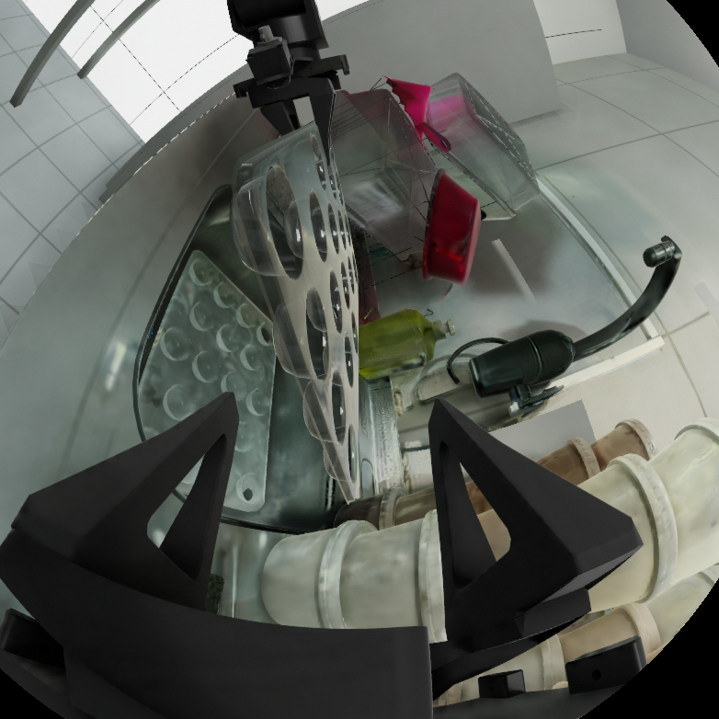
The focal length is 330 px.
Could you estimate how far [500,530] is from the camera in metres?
0.18

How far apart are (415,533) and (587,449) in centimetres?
21.8

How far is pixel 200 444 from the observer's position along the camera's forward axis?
77 mm

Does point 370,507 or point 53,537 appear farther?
point 370,507

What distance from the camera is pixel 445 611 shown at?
0.261 ft

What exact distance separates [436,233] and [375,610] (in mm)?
462

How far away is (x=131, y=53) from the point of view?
77.6cm

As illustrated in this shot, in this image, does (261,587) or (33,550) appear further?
(261,587)

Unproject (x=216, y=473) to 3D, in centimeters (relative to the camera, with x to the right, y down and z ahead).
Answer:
(-4.3, 3.7, 9.1)

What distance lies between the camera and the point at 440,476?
0.10 m

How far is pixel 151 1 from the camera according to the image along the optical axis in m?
0.55

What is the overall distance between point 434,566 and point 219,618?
0.19m

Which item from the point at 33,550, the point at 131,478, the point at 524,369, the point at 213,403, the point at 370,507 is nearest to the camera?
the point at 33,550

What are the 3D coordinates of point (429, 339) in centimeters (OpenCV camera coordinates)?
(11.8, -3.2, 53.6)

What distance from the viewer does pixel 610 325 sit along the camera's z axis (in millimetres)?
416

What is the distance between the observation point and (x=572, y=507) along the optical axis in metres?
0.05

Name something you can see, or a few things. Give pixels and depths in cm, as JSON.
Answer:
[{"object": "clear plastic mold tray", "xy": [318, 316], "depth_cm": 17.5}, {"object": "clear plastic box", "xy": [475, 130], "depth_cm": 46.4}, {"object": "black tap", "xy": [535, 352], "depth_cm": 41.8}, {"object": "red plastic bowl", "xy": [452, 242], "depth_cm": 45.0}]

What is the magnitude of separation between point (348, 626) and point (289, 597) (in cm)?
5.0
